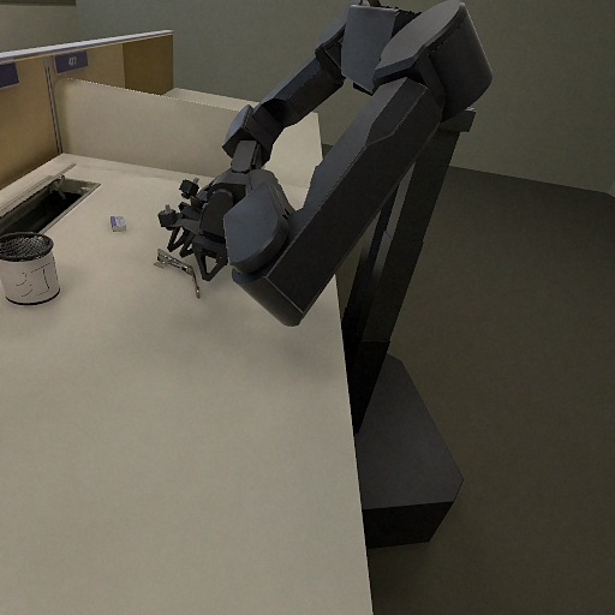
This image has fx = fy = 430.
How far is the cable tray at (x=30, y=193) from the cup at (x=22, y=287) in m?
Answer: 0.36 m.
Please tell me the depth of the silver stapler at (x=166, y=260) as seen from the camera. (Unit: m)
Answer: 0.90 m.
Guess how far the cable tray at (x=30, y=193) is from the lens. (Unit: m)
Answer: 0.96 m.
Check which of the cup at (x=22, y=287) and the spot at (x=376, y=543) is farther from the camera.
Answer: The spot at (x=376, y=543).
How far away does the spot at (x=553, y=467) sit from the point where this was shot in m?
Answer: 1.61 m.
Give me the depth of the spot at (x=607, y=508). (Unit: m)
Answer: 1.50 m.
